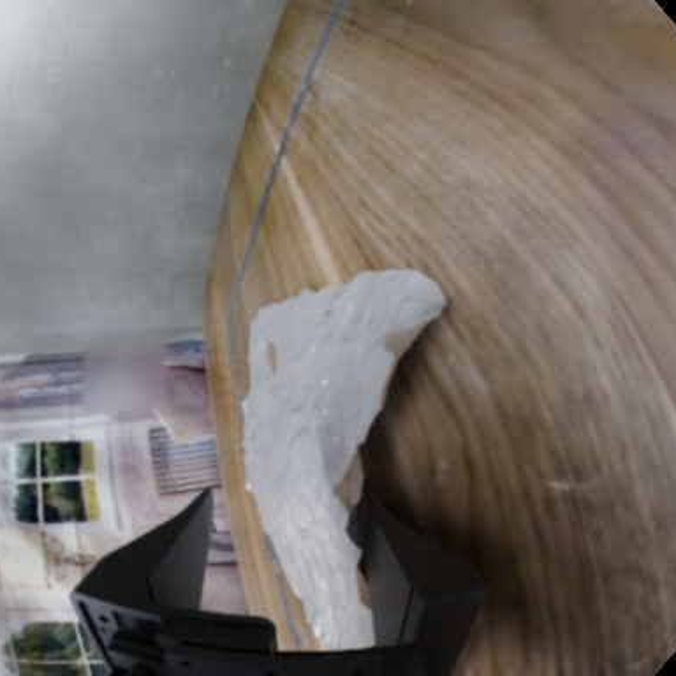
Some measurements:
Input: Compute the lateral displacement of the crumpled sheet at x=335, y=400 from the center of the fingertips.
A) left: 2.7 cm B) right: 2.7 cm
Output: B
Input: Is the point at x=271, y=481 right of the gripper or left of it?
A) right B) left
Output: B
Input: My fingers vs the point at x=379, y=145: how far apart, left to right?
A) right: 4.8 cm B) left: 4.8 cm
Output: A
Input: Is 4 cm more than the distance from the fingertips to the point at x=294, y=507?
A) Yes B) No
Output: B
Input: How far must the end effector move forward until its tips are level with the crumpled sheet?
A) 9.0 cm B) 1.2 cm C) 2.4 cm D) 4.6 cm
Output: D
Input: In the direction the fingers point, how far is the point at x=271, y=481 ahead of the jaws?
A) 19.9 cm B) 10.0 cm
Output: B
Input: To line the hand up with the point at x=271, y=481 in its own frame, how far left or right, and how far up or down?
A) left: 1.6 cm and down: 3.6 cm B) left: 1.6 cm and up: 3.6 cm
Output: A
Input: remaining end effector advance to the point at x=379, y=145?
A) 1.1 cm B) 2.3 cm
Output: A
